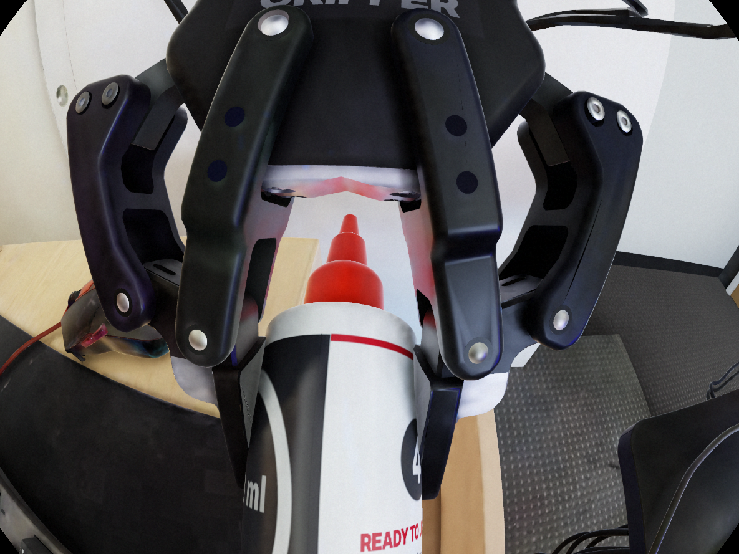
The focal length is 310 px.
The depth of the red cable at <46, 333> is 13 centimeters.
Ranking the spot at pixel <113, 348> and the white bottle at <365, 469> by depth, the farther comes out as the spot at pixel <113, 348>.
Between the spot at pixel <579, 452> and the spot at pixel <136, 481>, the one that lies farther from the camera is the spot at pixel <579, 452>.
Looking through the camera, the spot at pixel <99, 487> is about 8 centimeters away.
